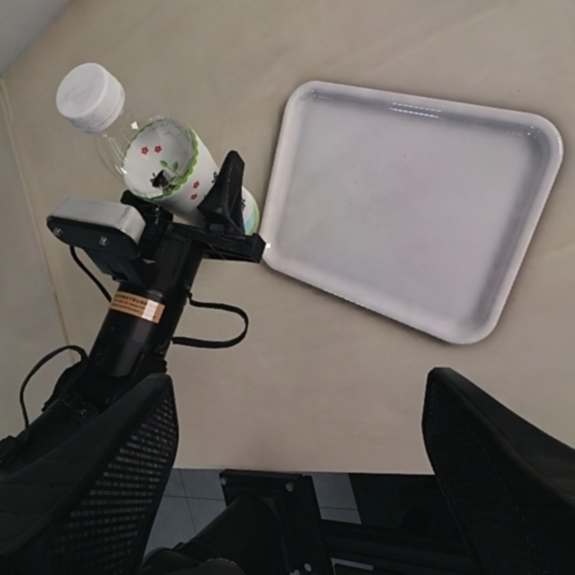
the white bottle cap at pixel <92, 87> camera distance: 27.6 cm
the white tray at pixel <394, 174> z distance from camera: 41.8 cm
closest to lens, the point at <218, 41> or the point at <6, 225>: the point at <218, 41>
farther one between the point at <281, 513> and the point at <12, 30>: the point at <12, 30>
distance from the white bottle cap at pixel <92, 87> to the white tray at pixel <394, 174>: 26.3 cm
